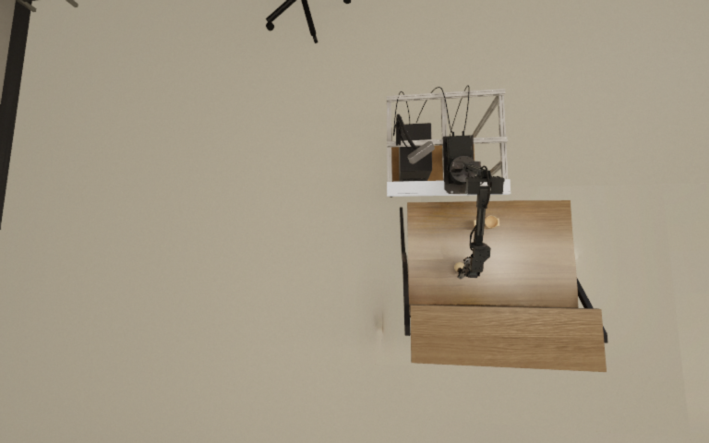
the surface at (534, 234) distance to camera = 122.1 cm.
farther from viewpoint the surface at (450, 178) vs the surface at (452, 308) = The surface at (450, 178).
additional distance the surface at (460, 137) beyond the surface at (524, 345) = 19.7 cm.
viewer distance to the surface at (530, 300) = 119.6 cm.
depth at the surface at (478, 202) = 94.3 cm.
direct distance the surface at (534, 234)–the surface at (530, 300) = 25.4 cm.
